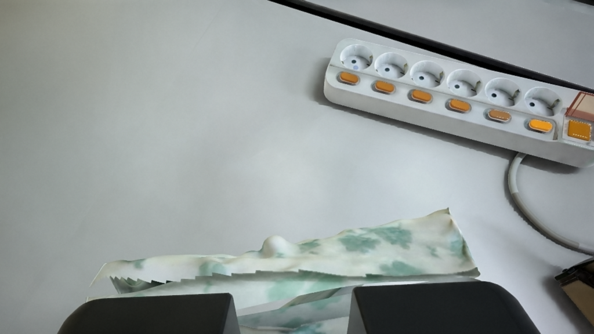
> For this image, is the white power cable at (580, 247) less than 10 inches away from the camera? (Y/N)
N
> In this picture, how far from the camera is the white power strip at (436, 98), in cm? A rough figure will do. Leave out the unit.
46
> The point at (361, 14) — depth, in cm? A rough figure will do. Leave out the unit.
57
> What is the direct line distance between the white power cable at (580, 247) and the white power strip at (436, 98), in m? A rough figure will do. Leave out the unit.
0.21
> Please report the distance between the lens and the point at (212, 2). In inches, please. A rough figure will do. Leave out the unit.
23
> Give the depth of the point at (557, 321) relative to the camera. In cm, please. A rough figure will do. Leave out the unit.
39
